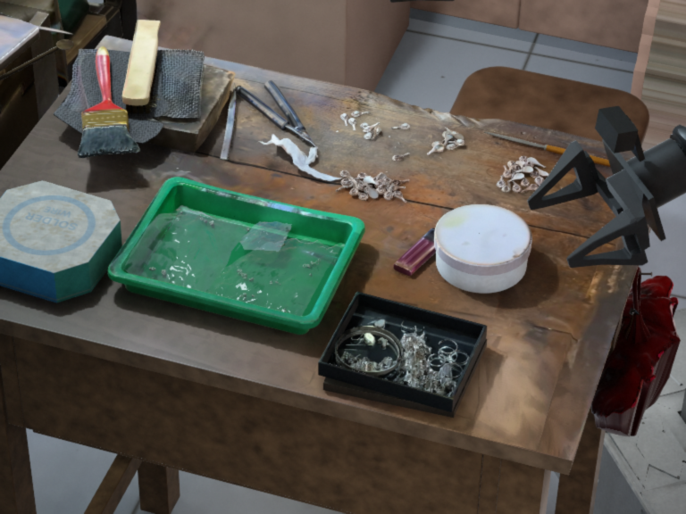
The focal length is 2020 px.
Operator: Find which of the black box @ x=468, y=333 and the spot at pixel x=632, y=52 lies farther from the camera. Reply in plain English.
Robot: The farther one is the spot at pixel x=632, y=52.
Operator: What depth does the camera see the spot at pixel x=424, y=195 at? Reply in plain English.
Robot: Roughly 2.30 metres from the viewpoint.
Operator: how far apart the green plastic container @ x=340, y=235 and the black box @ x=468, y=333
Reply in plain English.
Robot: I'd say 0.20 metres.
